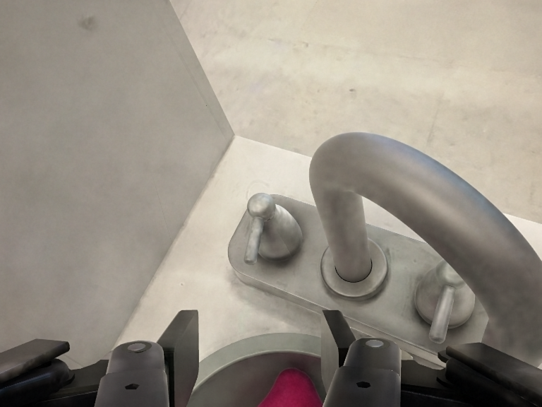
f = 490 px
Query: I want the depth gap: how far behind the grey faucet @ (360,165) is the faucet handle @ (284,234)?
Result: 129 mm.
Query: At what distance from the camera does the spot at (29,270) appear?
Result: 226 mm.
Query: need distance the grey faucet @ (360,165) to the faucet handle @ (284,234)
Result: 134 mm.
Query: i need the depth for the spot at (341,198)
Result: 182 mm.
